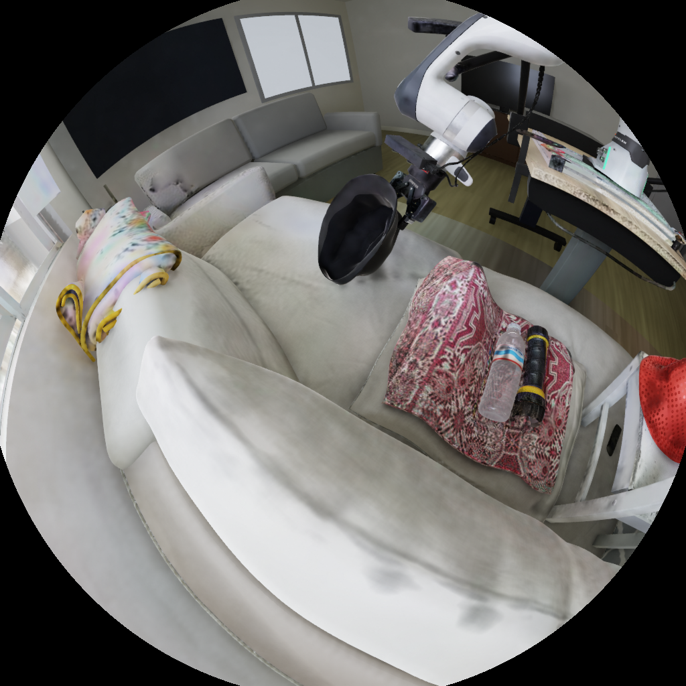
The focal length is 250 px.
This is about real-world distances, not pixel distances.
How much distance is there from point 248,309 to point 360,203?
1.313 ft

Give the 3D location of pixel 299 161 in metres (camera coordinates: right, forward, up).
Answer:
(-0.285, 1.286, 1.183)

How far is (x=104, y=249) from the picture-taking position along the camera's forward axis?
1.350ft

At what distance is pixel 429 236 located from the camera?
4.602 ft

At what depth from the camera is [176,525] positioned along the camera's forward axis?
18.5 cm

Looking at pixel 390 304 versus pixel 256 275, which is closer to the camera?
pixel 390 304

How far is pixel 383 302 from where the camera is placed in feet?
2.00

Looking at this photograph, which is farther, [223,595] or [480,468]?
[480,468]

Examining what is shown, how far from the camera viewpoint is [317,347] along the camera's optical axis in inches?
22.66

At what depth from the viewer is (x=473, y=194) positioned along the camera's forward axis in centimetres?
162.2

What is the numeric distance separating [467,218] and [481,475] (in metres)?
1.73

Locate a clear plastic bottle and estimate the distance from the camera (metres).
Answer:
(493,396), 0.349 metres

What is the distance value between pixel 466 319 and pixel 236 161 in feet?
6.41

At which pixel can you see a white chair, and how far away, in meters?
(562,516), 0.240 meters

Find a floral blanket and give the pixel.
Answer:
(129, 238)

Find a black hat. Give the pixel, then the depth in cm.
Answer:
(344,236), 59.0 cm

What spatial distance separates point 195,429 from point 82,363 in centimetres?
48.8

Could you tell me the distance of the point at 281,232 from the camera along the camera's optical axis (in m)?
0.86

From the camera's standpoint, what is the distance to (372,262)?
1.689 feet

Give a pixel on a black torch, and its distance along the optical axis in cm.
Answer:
(528, 391), 33.7 cm

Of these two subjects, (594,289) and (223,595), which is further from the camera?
(594,289)

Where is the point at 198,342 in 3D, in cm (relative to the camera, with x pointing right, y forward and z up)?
(-21.4, 32.4, 0.1)

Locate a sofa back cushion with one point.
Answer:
(399, 540)
